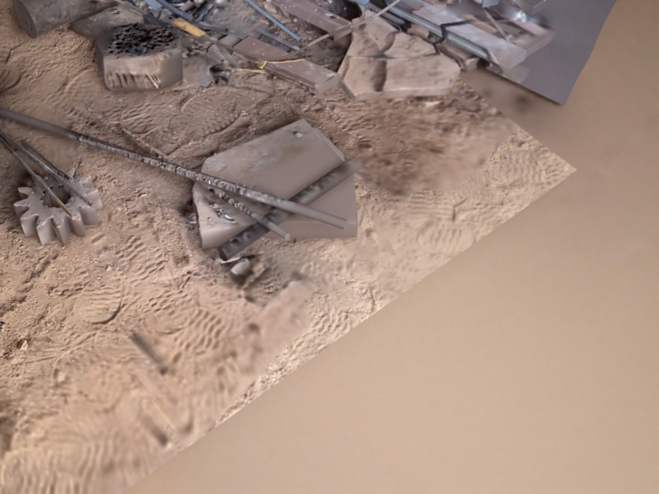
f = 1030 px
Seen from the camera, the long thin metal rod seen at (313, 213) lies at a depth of 2.22 m.
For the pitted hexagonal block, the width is 0.22 m.
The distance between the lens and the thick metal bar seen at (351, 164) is 2.38 m.
